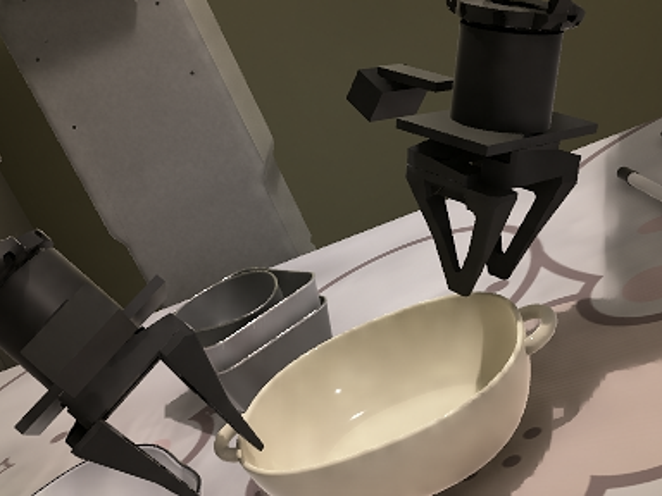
Question: what's the gap in depth from pixel x=324, y=481 to pixel x=64, y=43
A rough figure will do. Tell me briefly.
Answer: 55 cm farther.

Question: Less than 260 cm from the camera: is that where pixel x=81, y=107 is? True or false?
Answer: True

Question: How far from the camera would you say pixel x=497, y=116 is? A rough figure will do. Tell me briefly.
Answer: I'd estimate 56 cm.

Question: What's the distance to pixel x=168, y=243 from the camera position? A rough figure will do. Tell me briefly.
Answer: 113 cm from the camera.

Question: How far is pixel x=547, y=154 from where the picture was taken? A rough figure will do. Tell me briefly.
Answer: Roughly 58 cm.

Question: I'm checking: pixel x=316, y=298 further than 100 cm from the camera? True or false?
Answer: False

